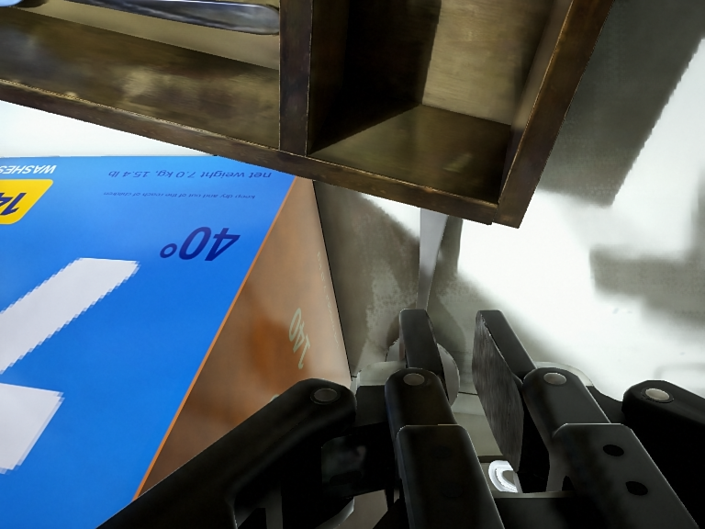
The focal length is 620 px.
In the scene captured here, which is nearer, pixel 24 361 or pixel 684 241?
pixel 24 361

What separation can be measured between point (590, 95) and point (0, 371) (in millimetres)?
208

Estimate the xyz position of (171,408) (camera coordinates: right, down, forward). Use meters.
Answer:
(-0.050, 0.039, 0.169)

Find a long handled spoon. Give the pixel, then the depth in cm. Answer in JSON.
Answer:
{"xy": [433, 232], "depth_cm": 25.2}

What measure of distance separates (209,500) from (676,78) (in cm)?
18.4

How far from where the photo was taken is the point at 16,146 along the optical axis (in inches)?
11.77

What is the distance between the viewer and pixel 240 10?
7.86 inches

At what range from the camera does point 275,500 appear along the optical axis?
0.346ft

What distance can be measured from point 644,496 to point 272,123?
0.150m

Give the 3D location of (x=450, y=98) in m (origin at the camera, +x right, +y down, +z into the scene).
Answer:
(0.033, -0.056, 0.208)

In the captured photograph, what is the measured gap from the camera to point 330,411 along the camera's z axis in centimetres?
11.6

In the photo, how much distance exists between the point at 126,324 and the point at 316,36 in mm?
106

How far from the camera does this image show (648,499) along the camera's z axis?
87 mm

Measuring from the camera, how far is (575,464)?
97mm

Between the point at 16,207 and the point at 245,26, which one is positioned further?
the point at 16,207

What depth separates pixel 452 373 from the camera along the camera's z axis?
1.059 ft

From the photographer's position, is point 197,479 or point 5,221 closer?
point 197,479

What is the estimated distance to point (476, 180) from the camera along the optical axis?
18.9cm
